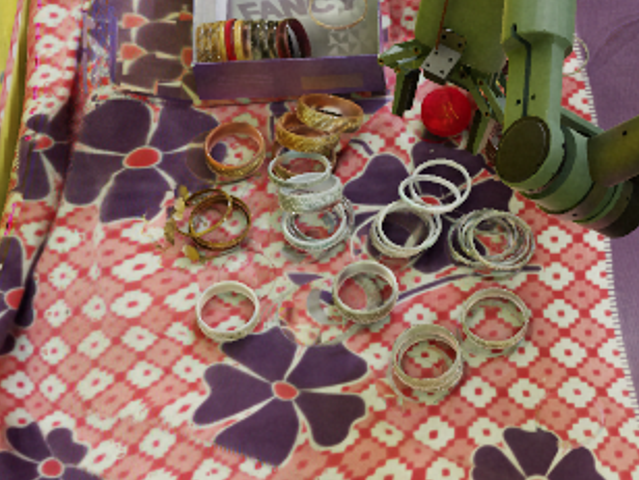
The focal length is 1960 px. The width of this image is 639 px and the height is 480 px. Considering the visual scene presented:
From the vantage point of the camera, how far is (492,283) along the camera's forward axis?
1977 mm

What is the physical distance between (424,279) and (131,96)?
401mm

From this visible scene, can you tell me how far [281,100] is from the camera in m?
2.130

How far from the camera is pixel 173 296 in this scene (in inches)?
78.51

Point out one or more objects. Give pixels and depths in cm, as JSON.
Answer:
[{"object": "single copper bangle", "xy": [214, 138], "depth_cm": 209.6}, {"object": "single wide white bangle", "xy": [218, 337], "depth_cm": 195.3}]

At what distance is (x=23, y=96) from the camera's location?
2.260 meters

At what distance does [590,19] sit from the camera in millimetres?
2166

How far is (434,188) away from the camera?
2.053 m

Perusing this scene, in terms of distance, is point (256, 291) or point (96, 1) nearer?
point (256, 291)

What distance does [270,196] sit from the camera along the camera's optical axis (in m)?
2.058

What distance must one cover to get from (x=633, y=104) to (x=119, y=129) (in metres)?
0.553

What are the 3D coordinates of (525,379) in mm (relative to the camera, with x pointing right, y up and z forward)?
(200, -135, 1911)

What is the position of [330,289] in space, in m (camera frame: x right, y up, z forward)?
(0.012, -0.050, 1.988)

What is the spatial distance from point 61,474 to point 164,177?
1.176 ft

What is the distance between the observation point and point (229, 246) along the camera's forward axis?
2015mm

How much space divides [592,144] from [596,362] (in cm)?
32.9
